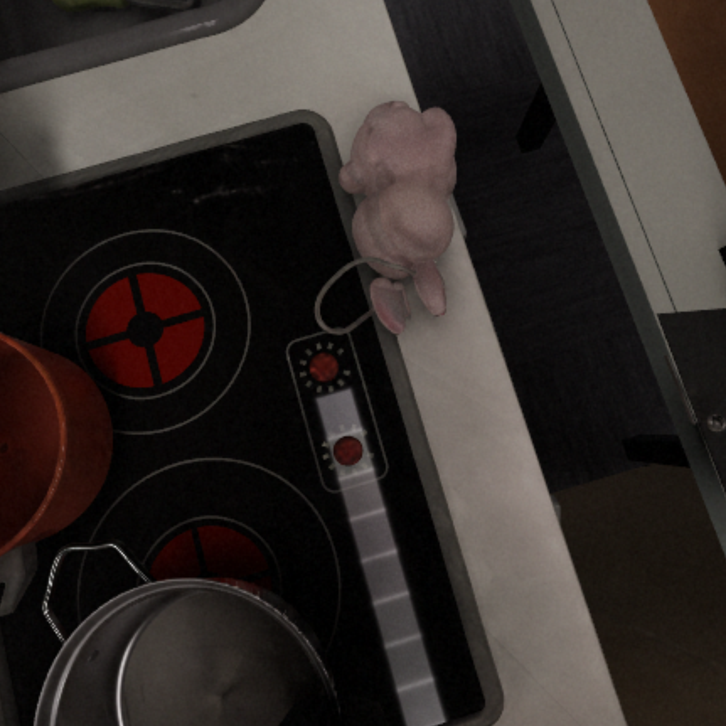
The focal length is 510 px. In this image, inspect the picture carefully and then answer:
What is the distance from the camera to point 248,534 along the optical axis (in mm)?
212

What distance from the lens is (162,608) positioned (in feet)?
0.63

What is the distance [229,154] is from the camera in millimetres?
234

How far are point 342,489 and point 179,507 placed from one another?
0.07 m

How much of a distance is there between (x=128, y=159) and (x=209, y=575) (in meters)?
0.18

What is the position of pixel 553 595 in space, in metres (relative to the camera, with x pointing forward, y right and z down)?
(0.209, 0.079, 0.096)

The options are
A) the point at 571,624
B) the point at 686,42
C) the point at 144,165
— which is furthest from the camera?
the point at 686,42

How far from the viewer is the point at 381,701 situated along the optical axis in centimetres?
20.2

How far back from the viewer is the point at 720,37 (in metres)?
0.29

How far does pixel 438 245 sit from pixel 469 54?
0.91 meters

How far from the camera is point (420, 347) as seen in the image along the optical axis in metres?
0.22

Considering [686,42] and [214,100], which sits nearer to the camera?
[214,100]

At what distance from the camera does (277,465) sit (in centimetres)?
21.5

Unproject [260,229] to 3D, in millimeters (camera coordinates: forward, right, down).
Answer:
(229, -45, -59)

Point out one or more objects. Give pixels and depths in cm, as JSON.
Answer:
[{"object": "pink stuffed bunny", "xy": [393, 165], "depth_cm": 20.4}]

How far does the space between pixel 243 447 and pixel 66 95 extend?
0.604ft

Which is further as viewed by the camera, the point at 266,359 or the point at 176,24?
the point at 176,24

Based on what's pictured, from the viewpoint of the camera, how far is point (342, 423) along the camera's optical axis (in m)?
0.22
